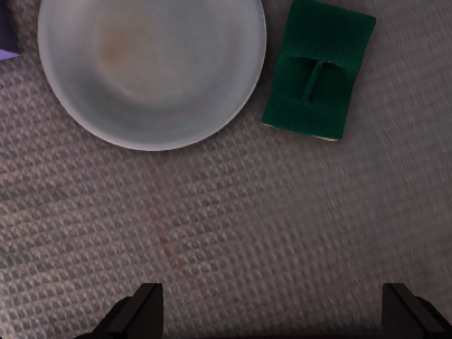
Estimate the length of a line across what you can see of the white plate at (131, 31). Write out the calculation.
Actual size ≈ 17.7 cm
Edge pixels: (36, 34), (266, 34)
Size in the image = 266 − 36 = 230 px
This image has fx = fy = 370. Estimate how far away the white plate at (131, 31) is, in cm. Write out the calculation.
Depth = focal length × actual size / size in the image = 370 × 17.7 / 230 = 28.5 cm
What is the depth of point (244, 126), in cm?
30.6
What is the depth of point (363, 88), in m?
0.30
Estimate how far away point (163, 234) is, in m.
0.31
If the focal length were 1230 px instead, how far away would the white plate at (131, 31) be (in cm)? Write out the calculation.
Depth = focal length × actual size / size in the image = 1230 × 17.7 / 230 = 94.7 cm
